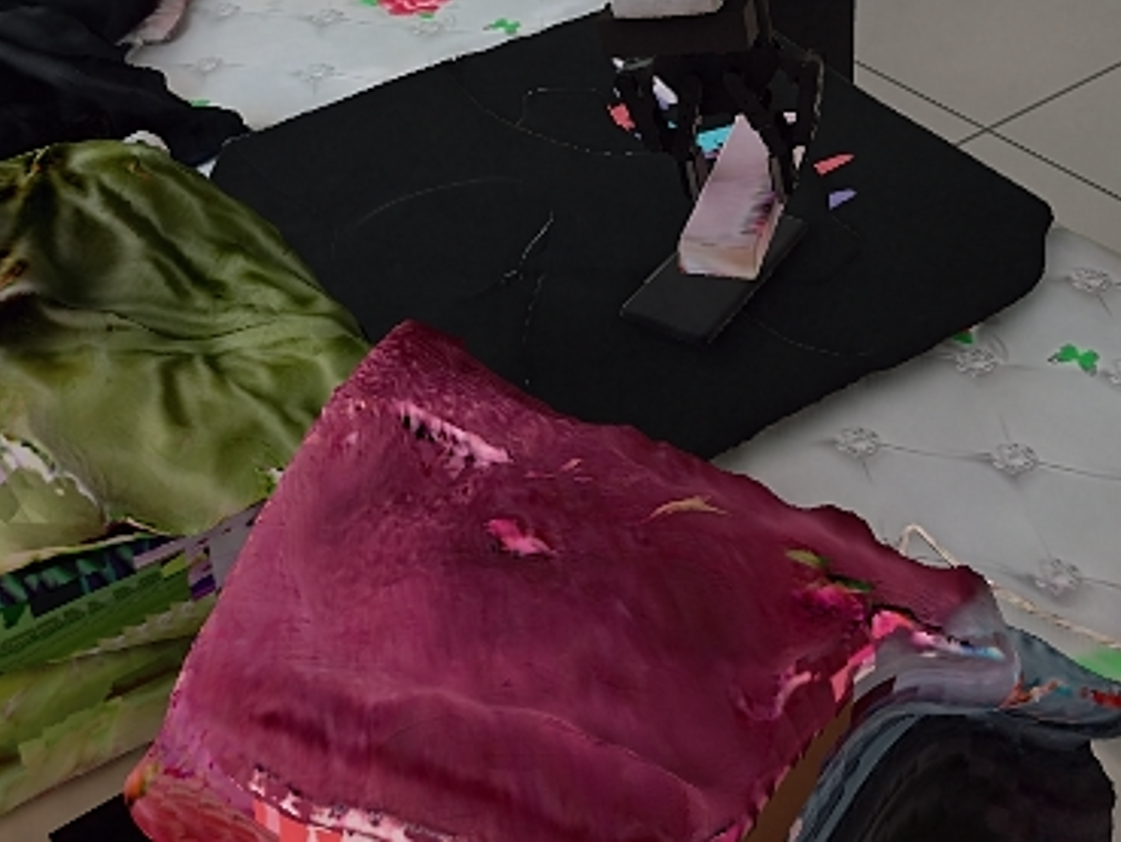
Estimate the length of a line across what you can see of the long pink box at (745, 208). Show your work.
True size: about 5.5 cm
Edge pixels: (702, 188), (777, 223)
Size in the image = sqrt((777 - 702)^2 + (223 - 188)^2) = 83 px
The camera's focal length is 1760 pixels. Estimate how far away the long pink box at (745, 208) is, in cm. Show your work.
Distance = focal length * true size / size in the image = 1760 * 5.5 / 83 = 116.6 cm
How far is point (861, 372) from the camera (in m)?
1.25
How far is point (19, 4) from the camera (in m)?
1.56
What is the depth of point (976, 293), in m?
1.31
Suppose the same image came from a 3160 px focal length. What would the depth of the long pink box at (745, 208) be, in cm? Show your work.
Distance = focal length * true size / size in the image = 3160 * 5.5 / 83 = 209.4 cm
